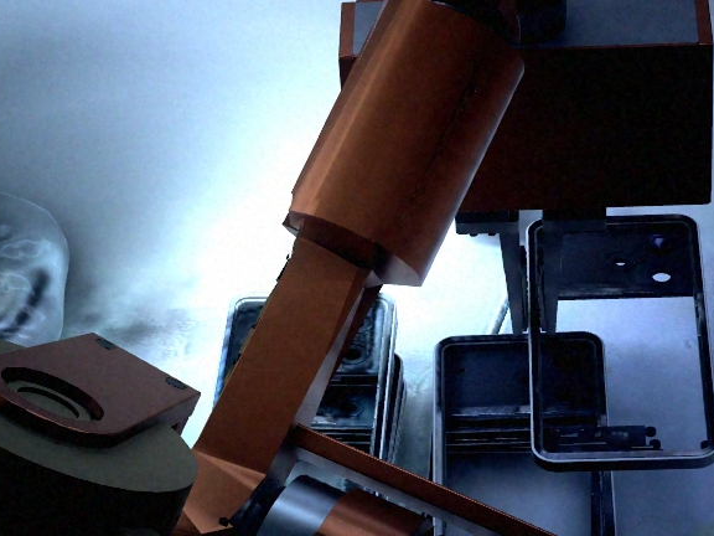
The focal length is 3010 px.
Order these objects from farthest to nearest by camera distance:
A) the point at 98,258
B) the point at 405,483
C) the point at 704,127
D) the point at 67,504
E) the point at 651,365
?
1. the point at 98,258
2. the point at 651,365
3. the point at 704,127
4. the point at 405,483
5. the point at 67,504

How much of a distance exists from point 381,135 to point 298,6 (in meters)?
0.65

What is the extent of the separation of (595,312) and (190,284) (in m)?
0.21

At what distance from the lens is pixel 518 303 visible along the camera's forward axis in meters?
1.35

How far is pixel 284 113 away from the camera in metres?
1.65

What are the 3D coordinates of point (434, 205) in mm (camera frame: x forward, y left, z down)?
(1107, -28, -23)

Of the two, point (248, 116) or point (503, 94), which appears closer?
point (503, 94)

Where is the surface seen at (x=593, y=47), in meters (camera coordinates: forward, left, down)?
(1.247, -0.098, -0.091)

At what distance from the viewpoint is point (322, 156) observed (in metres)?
1.11

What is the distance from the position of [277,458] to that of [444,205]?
4.45 inches

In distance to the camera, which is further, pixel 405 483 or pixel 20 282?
pixel 20 282

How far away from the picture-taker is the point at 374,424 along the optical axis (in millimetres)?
1363

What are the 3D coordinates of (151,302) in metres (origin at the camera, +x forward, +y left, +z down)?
(1.524, 0.104, 0.017)

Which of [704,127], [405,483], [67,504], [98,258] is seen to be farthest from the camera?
[98,258]

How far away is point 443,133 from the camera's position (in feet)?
3.63

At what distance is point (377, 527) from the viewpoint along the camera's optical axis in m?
1.06

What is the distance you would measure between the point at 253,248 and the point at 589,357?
8.50 inches

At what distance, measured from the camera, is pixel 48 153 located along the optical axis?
1.64 meters

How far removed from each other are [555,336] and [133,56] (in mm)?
387

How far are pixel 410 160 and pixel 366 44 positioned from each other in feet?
0.19

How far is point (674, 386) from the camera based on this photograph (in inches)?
56.93

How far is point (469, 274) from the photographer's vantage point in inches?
60.08

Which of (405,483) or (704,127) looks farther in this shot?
(704,127)
